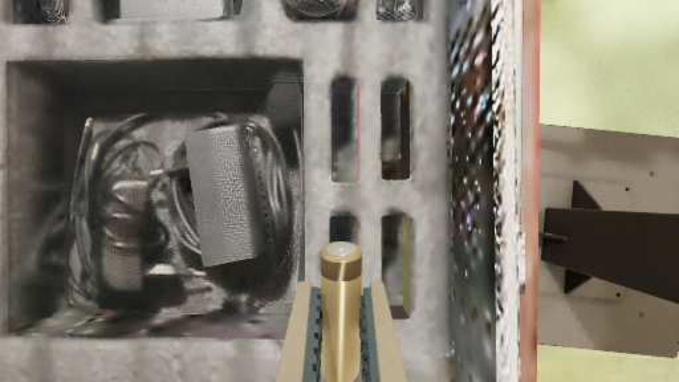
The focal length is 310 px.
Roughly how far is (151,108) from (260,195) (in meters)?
0.10

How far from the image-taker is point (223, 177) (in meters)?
0.16

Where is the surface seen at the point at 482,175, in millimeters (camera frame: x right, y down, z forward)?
(60, -6, 130)

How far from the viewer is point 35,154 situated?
0.18 meters

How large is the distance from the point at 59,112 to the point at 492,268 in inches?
10.23

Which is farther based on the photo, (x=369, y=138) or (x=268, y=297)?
(x=268, y=297)

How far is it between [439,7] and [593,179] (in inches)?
29.59

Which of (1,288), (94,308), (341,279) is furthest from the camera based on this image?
(94,308)

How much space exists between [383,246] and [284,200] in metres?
0.07

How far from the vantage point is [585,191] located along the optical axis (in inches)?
25.80

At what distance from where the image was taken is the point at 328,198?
16.3 centimetres

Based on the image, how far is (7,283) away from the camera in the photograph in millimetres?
162

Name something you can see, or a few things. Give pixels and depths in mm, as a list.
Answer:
- open microphone case [488, 44]: 124 mm
- grey power adapter [227, 174]: 160 mm

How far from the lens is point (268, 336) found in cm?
16.5

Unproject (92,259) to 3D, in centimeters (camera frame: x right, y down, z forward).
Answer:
(-15.0, 4.2, 18.9)

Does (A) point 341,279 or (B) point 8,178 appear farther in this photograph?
(B) point 8,178

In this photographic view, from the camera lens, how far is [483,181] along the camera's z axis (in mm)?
129

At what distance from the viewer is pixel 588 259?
1.839 ft
